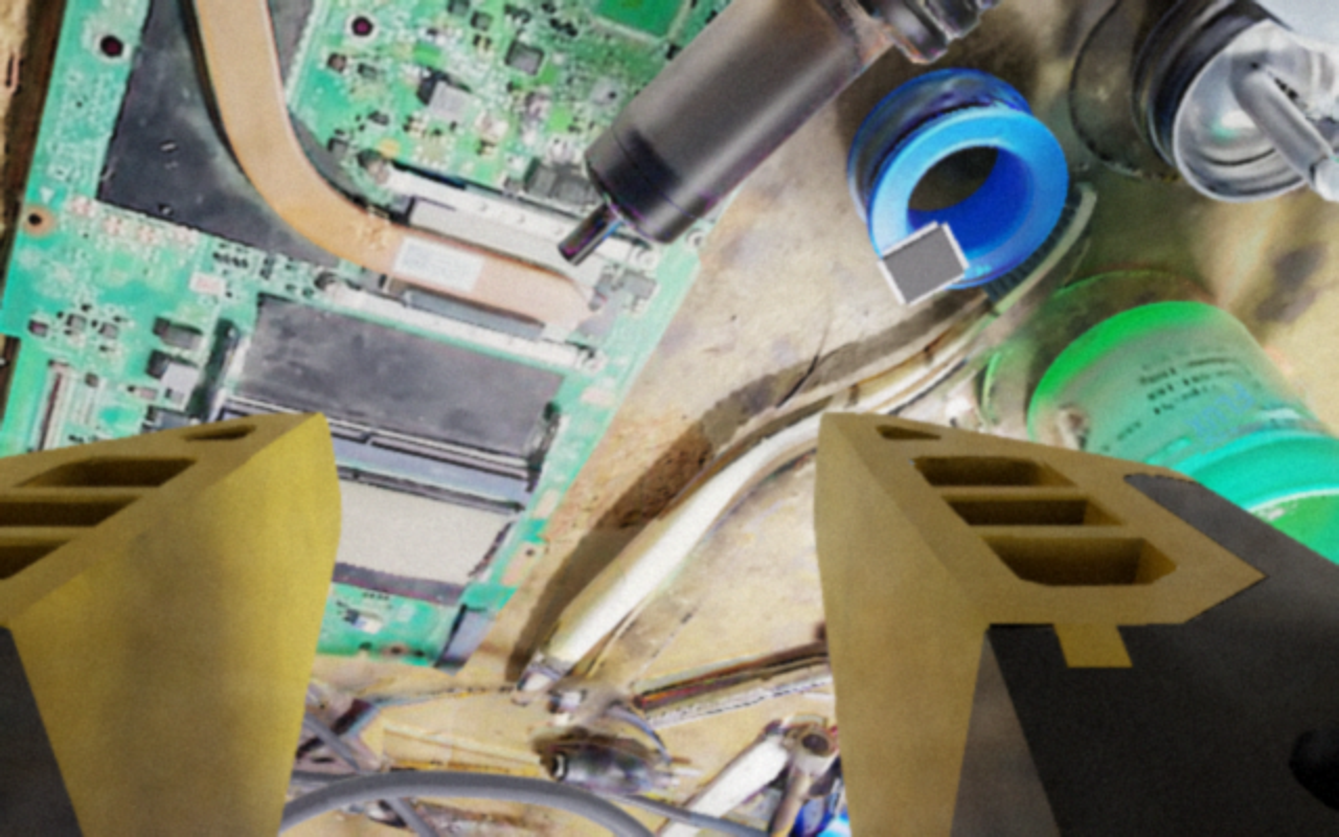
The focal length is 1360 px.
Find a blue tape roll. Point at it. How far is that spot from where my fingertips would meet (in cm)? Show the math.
Where the fingertips would meet: at (576, 464), depth ~ 13.9 cm
Blue tape roll: at (992, 243), depth ~ 27.4 cm
Ahead = object depth - fingertip depth = 27.4 - 13.9 = 13.5 cm
Right of the fingertips ~ 7.5 cm
Down from the fingertips ~ -4.0 cm
Distance = sqrt(ahead**2 + right**2 + down**2) = sqrt(13.5**2 + 7.5**2 + (-4.0)**2) = 16.0 cm
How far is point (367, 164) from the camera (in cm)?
25.6
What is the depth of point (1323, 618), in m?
0.076
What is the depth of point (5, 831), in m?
0.076
